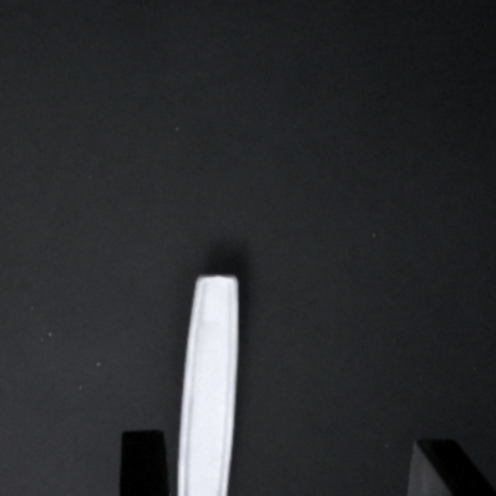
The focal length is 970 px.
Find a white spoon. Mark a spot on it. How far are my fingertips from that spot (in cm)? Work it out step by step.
Where the fingertips would meet: pixel (278, 488), depth: about 16.8 cm
White spoon: pixel (211, 398), depth: about 23.0 cm
Forward = object depth - fingertip depth = 23.0 - 16.8 = 6.2 cm
Right of the fingertips: about -0.7 cm
Down from the fingertips: about -0.6 cm
Total distance = sqrt(forward^2 + right^2 + down^2) = sqrt(6.2^2 + (-0.7)^2 + (-0.6)^2) = 6.3 cm
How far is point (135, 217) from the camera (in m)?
0.22
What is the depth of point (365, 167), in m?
0.21
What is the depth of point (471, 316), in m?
0.23
